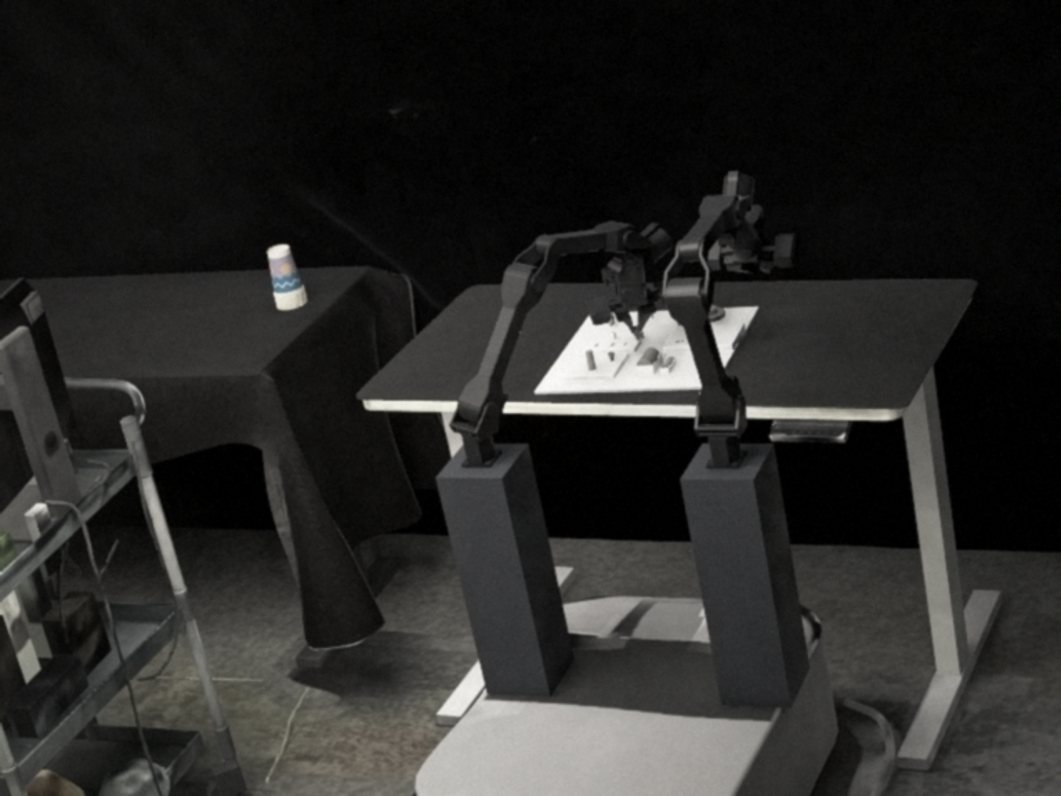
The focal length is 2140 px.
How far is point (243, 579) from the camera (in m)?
5.63
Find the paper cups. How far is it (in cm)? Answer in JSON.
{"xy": [286, 268], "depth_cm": 506.3}
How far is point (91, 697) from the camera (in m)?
4.19
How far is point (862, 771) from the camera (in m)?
4.35
